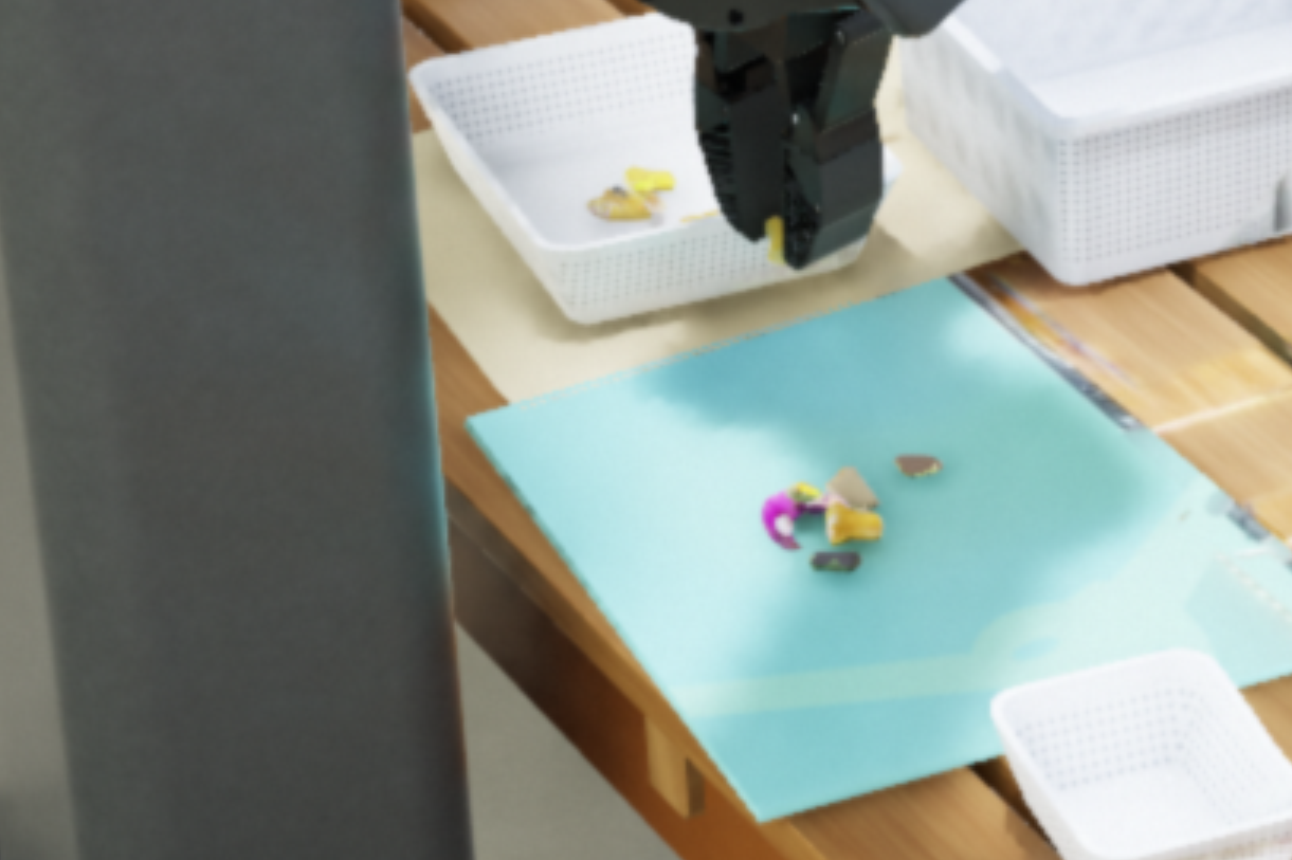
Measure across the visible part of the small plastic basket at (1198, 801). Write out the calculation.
Real size ≈ 7.9 cm
Opposite edges: (1057, 849), (1256, 718)
Size in the image = √((1256 − 1057)² + (849 − 718)²) = 238 px
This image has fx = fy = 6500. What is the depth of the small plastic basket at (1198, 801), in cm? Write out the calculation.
Distance from the camera = focal length × real size ÷ size in the image = 6500 × 7.9 ÷ 238 = 215.8 cm
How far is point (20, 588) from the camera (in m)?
2.183
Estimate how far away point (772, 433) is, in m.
2.318
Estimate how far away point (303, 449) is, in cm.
212.4
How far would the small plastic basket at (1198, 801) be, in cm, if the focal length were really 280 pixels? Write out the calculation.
Distance from the camera = focal length × real size ÷ size in the image = 280 × 7.9 ÷ 238 = 9.3 cm
